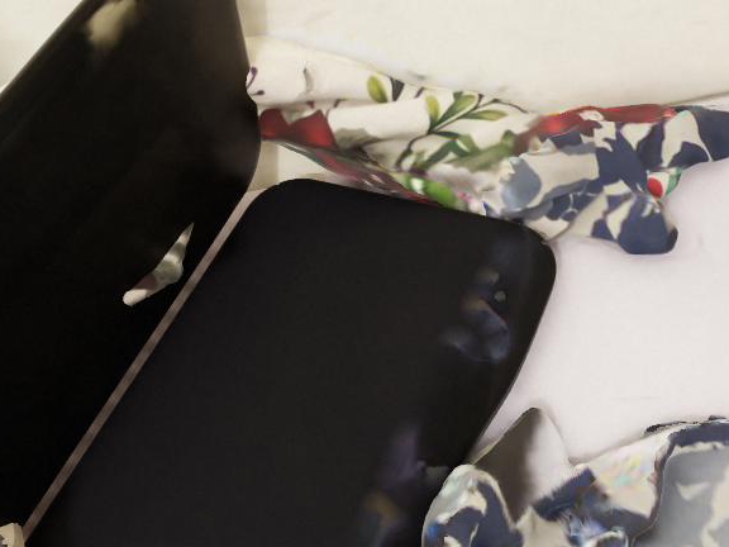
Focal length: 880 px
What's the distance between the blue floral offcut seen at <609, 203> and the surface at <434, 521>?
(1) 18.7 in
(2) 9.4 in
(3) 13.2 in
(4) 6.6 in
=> (4)
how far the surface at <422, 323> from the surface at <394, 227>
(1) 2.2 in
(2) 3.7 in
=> (1)
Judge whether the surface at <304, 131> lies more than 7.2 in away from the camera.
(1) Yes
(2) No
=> (1)
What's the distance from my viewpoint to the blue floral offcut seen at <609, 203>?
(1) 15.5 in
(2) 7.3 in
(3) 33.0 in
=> (1)
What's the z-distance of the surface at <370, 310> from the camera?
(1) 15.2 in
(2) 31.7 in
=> (1)
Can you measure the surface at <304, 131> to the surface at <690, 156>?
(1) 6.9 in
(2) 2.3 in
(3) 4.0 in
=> (1)
